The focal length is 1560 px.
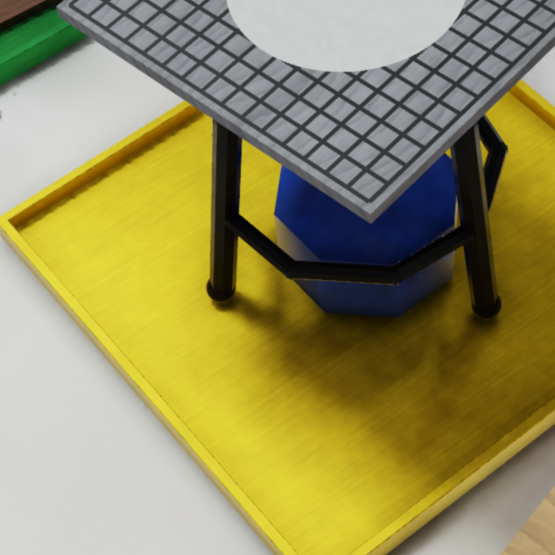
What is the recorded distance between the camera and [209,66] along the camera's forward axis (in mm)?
458

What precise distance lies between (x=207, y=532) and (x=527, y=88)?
8.63 inches

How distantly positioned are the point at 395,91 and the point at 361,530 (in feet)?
0.510

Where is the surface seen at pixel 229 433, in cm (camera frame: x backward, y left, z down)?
(-54.4, 1.7, 5.5)

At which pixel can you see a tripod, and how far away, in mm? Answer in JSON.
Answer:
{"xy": [467, 172], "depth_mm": 500}

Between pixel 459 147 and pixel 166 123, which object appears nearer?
pixel 459 147

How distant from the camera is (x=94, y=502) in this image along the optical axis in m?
0.538

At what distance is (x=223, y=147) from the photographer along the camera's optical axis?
505 mm

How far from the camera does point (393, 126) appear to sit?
44.0 cm

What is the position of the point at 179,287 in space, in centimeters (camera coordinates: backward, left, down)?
(-58.1, 3.6, 0.4)

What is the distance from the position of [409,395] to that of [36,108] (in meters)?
0.206

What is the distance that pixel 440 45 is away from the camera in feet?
1.496

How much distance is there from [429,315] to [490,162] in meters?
0.063

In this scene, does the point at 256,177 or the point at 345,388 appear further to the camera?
the point at 256,177

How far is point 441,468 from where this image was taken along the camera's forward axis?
20.87 inches

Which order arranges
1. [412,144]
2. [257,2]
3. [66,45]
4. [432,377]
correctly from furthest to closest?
[66,45] → [432,377] → [257,2] → [412,144]

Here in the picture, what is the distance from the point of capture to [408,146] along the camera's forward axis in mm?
435

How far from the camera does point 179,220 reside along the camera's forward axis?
0.598 m
